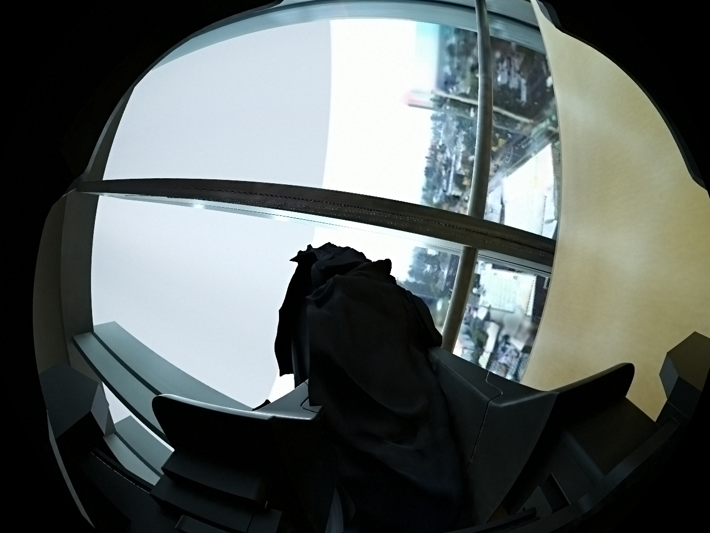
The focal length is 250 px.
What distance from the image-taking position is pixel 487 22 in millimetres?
438

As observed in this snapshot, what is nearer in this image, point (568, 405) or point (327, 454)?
point (568, 405)

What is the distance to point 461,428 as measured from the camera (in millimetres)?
63

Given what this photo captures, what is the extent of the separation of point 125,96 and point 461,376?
87mm

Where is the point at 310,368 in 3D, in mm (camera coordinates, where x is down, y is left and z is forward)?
(27, 12, 63)

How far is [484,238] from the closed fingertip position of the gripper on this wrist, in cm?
44.8

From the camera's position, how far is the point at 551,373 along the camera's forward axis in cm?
31.9

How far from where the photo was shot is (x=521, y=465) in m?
0.033

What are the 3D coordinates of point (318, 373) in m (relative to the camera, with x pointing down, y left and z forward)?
(0.029, 0.010, 0.063)

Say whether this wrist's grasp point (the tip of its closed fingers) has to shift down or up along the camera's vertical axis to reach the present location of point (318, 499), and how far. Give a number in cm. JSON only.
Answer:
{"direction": "down", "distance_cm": 1.9}

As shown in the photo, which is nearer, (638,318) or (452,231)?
(638,318)

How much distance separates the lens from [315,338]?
6.7 centimetres

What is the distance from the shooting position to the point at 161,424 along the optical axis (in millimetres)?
35

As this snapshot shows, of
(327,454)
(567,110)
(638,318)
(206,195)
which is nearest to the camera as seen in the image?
(327,454)

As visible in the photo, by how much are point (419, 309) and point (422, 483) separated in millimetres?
70

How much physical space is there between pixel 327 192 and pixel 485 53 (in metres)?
0.591

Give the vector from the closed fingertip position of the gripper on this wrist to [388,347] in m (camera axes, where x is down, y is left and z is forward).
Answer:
(-0.016, 0.003, -0.029)

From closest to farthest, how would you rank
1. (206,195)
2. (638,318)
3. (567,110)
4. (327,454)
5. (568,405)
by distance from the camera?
(568,405) < (327,454) < (638,318) < (567,110) < (206,195)

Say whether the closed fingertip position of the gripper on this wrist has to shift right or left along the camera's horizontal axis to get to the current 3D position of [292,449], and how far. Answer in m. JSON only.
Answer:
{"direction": "left", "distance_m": 0.025}

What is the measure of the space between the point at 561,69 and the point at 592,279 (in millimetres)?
487

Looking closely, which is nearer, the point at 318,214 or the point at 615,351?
the point at 615,351

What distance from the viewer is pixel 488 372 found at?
0.221ft

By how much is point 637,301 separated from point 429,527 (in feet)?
1.138

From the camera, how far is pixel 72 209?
0.833m

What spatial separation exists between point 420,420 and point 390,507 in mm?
29

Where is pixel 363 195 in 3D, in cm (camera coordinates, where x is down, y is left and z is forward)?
(-14.5, -1.6, 50.8)

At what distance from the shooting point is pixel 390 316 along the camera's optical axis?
0.085m
